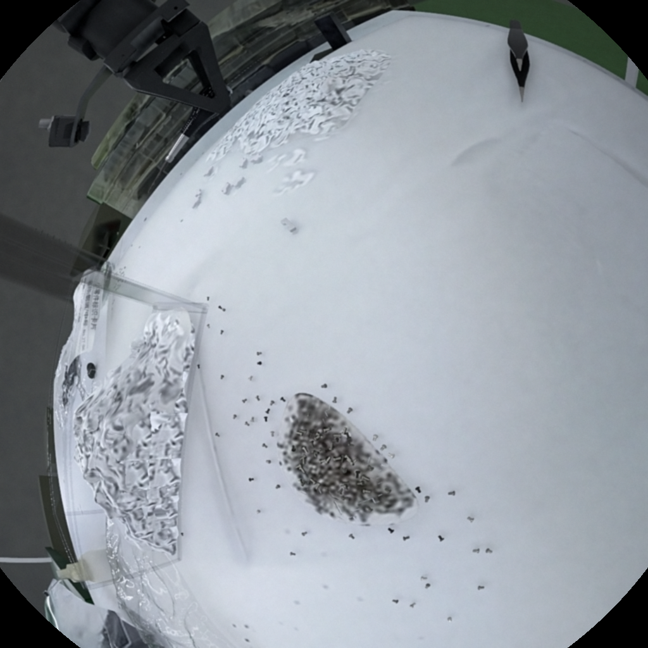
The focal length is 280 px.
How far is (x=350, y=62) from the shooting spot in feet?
0.360

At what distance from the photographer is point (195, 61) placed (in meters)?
0.144

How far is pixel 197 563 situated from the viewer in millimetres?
84

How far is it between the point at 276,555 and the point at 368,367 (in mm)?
71

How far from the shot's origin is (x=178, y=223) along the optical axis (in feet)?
0.515

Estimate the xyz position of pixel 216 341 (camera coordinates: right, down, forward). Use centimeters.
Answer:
(-4.3, 0.7, 10.6)

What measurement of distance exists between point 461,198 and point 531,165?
0.094 ft

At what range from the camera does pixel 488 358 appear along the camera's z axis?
5.8cm

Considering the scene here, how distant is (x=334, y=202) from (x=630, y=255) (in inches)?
3.88

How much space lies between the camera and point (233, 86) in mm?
229

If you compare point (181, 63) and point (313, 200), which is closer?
point (313, 200)

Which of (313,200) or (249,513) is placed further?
(313,200)

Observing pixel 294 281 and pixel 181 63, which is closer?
pixel 294 281

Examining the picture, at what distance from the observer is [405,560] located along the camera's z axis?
5.2 cm

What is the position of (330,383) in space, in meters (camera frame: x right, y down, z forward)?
(0.002, 0.017, 0.077)

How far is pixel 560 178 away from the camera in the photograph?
0.055m

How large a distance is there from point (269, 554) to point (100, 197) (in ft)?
1.409
